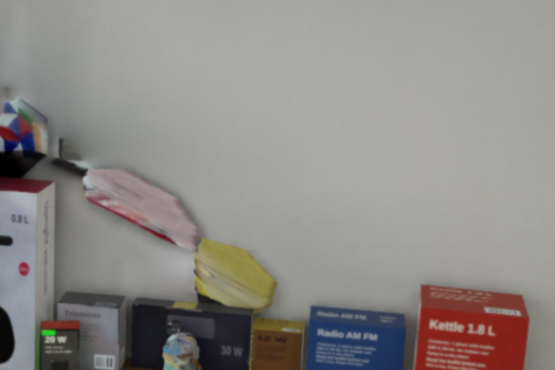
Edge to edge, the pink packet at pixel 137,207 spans 9 cm.
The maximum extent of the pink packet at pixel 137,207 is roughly 24 cm.
